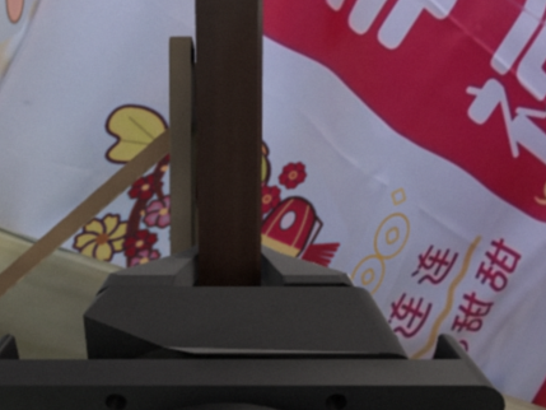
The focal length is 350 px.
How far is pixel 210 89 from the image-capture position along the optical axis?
0.365 feet

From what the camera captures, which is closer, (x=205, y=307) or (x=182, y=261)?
(x=205, y=307)

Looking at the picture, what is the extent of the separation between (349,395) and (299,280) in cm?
3.0

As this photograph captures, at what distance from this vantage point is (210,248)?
12.2 centimetres

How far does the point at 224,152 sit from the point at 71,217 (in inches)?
6.06

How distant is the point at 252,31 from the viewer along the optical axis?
0.358 feet

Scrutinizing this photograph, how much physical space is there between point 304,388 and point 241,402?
1.2 centimetres

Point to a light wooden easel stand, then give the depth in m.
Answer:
(185, 120), 0.177 m

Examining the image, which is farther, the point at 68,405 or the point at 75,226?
the point at 75,226

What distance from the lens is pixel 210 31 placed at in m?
0.108

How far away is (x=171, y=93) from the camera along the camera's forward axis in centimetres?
17.5

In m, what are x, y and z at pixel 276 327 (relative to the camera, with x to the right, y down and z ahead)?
(0.000, 0.027, 0.081)

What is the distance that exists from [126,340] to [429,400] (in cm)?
6.1

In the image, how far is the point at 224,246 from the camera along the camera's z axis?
12.2cm

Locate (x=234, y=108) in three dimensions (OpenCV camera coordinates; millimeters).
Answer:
(-13, -32, 113)

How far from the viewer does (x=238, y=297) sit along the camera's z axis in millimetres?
88

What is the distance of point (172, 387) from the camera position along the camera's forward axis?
0.064 meters

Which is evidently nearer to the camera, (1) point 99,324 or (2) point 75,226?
(1) point 99,324
